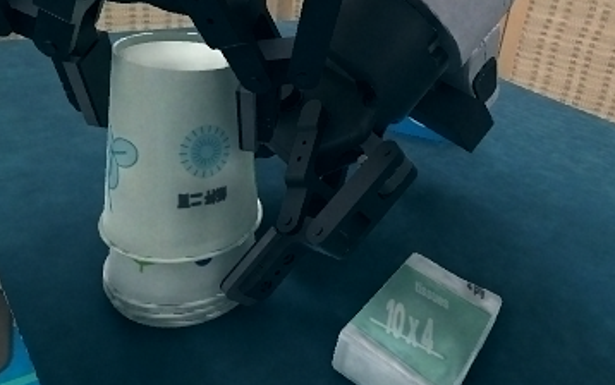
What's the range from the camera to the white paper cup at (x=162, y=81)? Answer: Along the camera's viewing axis, the white paper cup at (x=162, y=81) is 0.203 m out.
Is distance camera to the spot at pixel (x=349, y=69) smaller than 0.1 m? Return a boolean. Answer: False
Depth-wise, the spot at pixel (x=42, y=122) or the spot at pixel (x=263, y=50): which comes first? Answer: Checking the spot at pixel (x=42, y=122) against the spot at pixel (x=263, y=50), the one with less depth is the spot at pixel (x=263, y=50).
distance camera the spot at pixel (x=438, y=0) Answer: The camera's distance to the spot at pixel (x=438, y=0) comes out to 0.236 m.
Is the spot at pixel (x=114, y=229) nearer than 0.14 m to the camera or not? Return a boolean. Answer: False
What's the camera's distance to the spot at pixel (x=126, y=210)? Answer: The spot at pixel (x=126, y=210) sits 0.233 m from the camera.
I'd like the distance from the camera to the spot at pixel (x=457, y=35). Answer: The distance between the lens and the spot at pixel (x=457, y=35) is 0.246 m.
